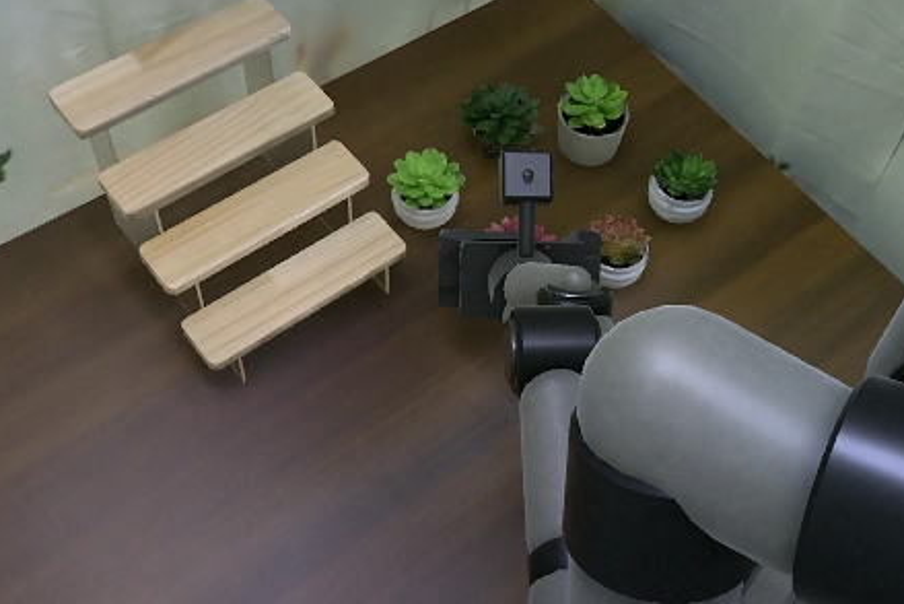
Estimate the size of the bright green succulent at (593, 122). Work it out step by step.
Actual size ~ 8.7 cm
Edges: (593, 76), (593, 164)
Size in the image = 164 - 76 = 88 px
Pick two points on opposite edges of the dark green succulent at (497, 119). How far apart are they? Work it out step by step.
Actual size ~ 7.5 cm
Edges: (463, 125), (539, 114)
Size in the image = sqrt((539 - 463)**2 + (125 - 114)**2) = 77 px
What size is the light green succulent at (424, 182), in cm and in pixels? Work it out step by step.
Actual size ~ 7.6 cm
Edges: (410, 226), (436, 148)
Size in the image = sqrt((436 - 410)**2 + (226 - 148)**2) = 82 px
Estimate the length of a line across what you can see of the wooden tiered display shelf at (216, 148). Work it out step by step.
Actual size ~ 26.1 cm
Edges: (156, 39), (309, 315)
Size in the image = sqrt((309 - 156)**2 + (315 - 39)**2) = 316 px
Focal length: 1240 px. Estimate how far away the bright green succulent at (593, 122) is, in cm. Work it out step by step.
Distance = focal length * actual size / size in the image = 1240 * 8.7 / 88 = 122.6 cm
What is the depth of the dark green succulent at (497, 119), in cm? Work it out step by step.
Distance = focal length * actual size / size in the image = 1240 * 7.5 / 77 = 120.8 cm
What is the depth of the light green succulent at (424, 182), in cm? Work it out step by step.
Distance = focal length * actual size / size in the image = 1240 * 7.6 / 82 = 114.9 cm
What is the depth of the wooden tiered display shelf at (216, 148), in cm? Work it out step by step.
Distance = focal length * actual size / size in the image = 1240 * 26.1 / 316 = 102.4 cm
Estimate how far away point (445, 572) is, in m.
0.982
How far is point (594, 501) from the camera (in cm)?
51.1
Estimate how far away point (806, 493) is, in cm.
46.4
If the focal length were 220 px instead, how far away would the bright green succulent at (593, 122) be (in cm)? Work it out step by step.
Distance = focal length * actual size / size in the image = 220 * 8.7 / 88 = 21.7 cm
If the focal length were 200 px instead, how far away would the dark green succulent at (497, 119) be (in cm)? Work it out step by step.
Distance = focal length * actual size / size in the image = 200 * 7.5 / 77 = 19.5 cm
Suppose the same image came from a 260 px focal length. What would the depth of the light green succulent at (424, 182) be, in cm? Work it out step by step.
Distance = focal length * actual size / size in the image = 260 * 7.6 / 82 = 24.1 cm
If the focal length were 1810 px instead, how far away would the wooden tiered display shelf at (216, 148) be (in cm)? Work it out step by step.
Distance = focal length * actual size / size in the image = 1810 * 26.1 / 316 = 149.5 cm
